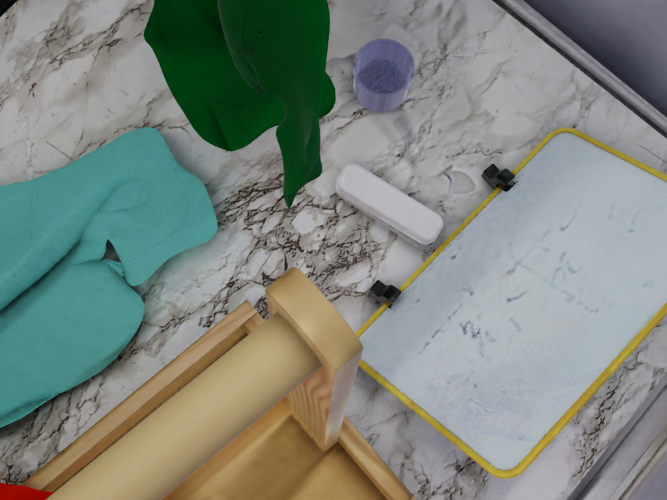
In this image, is the white whiteboard eraser near (350, 181) over 60 cm away from the camera? Write 1 for yes and 0 for no.
=> 1
Estimate the distance that separates the small whiteboard near (540, 269) and the surface at (299, 121). [cm] Number only.
=> 33.2
Give me the range from the camera to the surface at (70, 129). [cm] Number only.
=> 110.7
Tell me how far into the scene the surface at (299, 121) sits, measured from the camera. [cm] Number only.
=> 76.4
camera to the small whiteboard near (540, 269) distance pls
[cm] Number only.
=> 100.7
How far apart, point to point, are the surface at (70, 129) and the surface at (542, 126) (cm)? Number only.
=> 45.3
